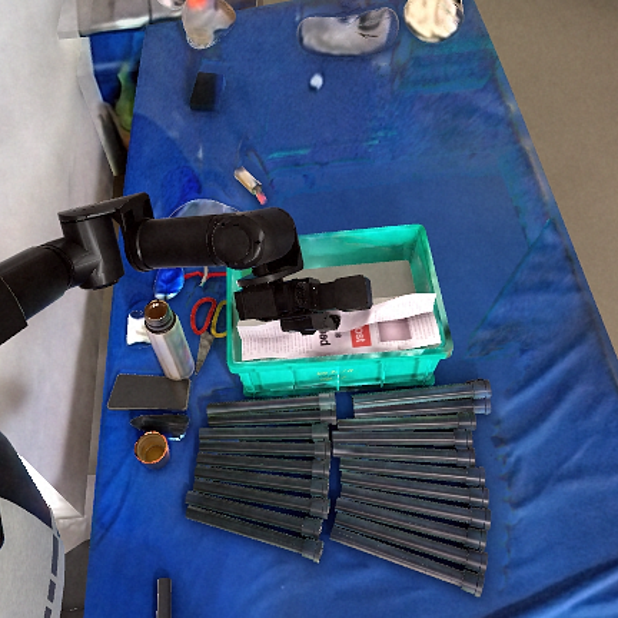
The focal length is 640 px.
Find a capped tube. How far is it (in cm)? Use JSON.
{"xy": [451, 511], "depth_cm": 108.1}
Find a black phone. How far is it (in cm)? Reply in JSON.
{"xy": [139, 389], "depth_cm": 132.7}
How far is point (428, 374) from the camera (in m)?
1.216
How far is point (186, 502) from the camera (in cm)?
116.8
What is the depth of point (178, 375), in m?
1.312
